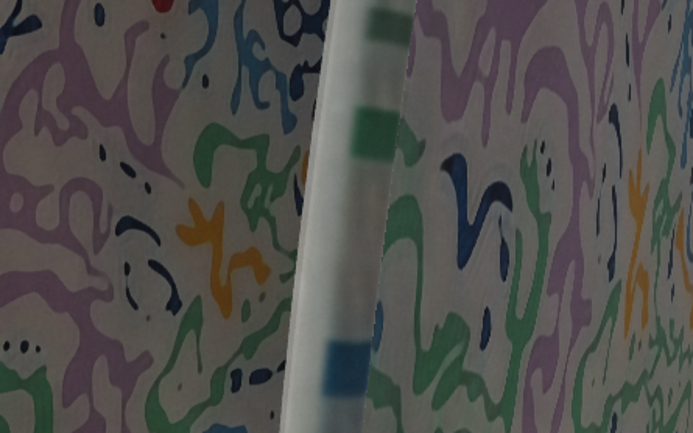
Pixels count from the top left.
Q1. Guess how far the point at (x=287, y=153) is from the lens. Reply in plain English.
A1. The range from the camera to the point at (x=287, y=153) is 230 millimetres.

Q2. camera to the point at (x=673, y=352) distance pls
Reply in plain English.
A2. The distance between the lens and the point at (x=673, y=352) is 200 millimetres.

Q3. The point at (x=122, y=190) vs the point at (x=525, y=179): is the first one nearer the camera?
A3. No

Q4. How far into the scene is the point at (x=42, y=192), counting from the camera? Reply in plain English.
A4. Measured from the camera, the point at (x=42, y=192) is 181 millimetres away.

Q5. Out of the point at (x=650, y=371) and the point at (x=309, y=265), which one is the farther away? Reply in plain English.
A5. In this photo, of the point at (x=650, y=371) and the point at (x=309, y=265), the more distant one is the point at (x=650, y=371).

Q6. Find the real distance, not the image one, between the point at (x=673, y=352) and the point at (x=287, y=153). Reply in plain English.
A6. A string stretched from the point at (x=673, y=352) to the point at (x=287, y=153) would measure 58 millimetres.

